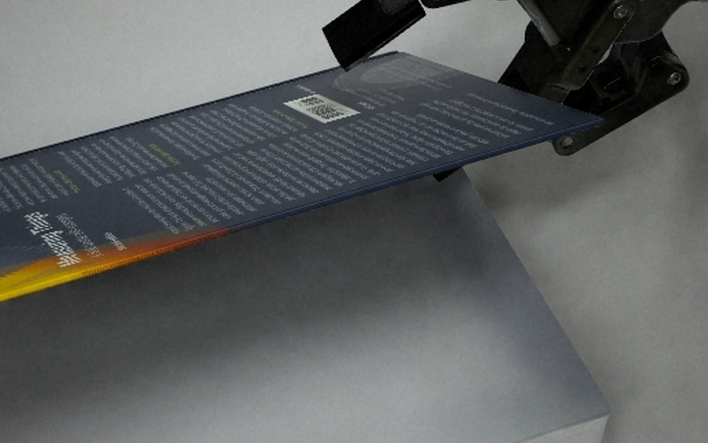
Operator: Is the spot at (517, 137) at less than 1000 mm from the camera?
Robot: Yes.
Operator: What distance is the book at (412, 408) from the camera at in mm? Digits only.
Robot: 722
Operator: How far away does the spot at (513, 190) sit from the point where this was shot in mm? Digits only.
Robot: 854
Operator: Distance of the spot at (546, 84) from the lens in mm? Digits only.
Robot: 766
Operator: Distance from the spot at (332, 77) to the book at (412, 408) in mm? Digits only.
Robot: 161
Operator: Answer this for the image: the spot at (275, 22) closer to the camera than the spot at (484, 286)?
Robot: No.
